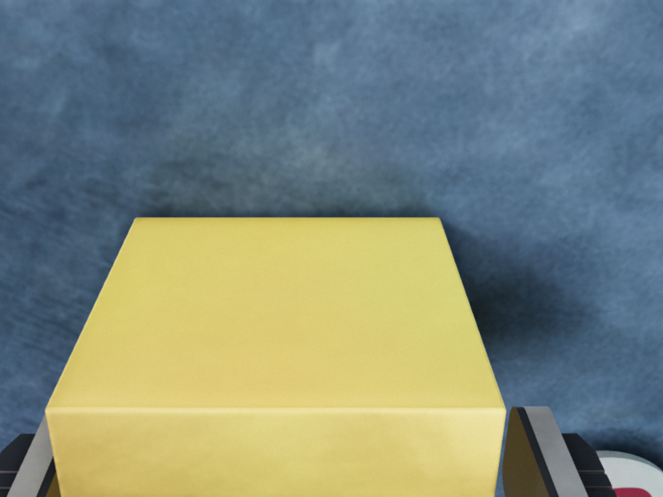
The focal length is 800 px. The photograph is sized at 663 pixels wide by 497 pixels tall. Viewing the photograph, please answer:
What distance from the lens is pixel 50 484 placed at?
0.445ft

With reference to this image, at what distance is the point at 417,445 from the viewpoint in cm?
12.2

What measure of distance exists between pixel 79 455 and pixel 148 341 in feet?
0.072

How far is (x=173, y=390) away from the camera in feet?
0.402

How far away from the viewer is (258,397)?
0.121 metres

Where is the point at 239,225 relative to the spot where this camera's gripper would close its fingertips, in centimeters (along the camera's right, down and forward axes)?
(-1.4, -4.2, 0.7)

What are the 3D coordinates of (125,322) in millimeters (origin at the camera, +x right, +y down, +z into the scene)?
(-36, 13, 140)

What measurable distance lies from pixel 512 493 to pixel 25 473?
93mm

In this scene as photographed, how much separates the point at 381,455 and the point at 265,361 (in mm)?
24

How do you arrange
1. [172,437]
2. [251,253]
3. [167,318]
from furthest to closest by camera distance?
[251,253], [167,318], [172,437]

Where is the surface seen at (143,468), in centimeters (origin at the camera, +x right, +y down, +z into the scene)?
(-2.9, 3.4, 12.3)

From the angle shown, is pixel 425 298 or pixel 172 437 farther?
pixel 425 298

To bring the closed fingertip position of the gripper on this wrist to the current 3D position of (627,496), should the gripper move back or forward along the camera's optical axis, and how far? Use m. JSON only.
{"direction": "forward", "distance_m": 0.028}

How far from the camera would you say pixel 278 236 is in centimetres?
17.1

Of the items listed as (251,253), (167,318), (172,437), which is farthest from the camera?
(251,253)

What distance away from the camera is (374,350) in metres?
0.133

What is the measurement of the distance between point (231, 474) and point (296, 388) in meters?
0.017

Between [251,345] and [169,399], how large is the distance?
1.9 centimetres

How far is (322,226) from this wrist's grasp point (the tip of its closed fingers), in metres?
0.043

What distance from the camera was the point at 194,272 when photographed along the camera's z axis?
6.16 inches

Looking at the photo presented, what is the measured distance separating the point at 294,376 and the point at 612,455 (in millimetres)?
121

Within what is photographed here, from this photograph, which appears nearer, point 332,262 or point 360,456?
point 360,456

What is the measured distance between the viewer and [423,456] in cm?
12.3

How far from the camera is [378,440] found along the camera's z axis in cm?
12.2

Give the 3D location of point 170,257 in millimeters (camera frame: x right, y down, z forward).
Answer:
(-33, 2, 162)

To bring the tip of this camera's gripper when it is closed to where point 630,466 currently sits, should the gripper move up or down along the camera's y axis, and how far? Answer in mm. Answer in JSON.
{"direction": "down", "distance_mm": 19}

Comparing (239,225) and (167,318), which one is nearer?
(167,318)
